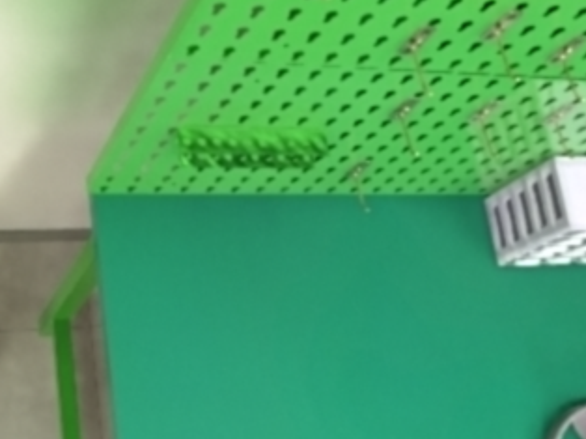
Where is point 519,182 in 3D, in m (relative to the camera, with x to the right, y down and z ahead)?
(0.445, -0.072, 1.919)

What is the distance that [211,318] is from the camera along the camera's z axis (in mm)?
1677

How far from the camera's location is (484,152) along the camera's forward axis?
177.0 cm

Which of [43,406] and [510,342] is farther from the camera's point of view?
[43,406]

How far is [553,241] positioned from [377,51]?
72.4 cm

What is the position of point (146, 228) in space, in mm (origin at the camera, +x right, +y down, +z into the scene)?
(-265, 17, 1685)

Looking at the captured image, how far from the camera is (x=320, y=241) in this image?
182.4cm

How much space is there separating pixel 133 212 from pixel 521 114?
2.258ft

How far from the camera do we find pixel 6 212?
2.248 m

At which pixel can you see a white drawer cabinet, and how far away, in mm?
[530, 230], 1898 mm

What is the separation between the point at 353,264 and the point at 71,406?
2.631ft

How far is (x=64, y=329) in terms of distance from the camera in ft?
7.303

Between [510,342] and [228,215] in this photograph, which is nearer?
[228,215]

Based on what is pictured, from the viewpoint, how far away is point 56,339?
221.1 cm

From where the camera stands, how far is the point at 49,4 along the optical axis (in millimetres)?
1448

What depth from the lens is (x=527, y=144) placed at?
5.800ft

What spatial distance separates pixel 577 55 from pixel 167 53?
24.08 inches
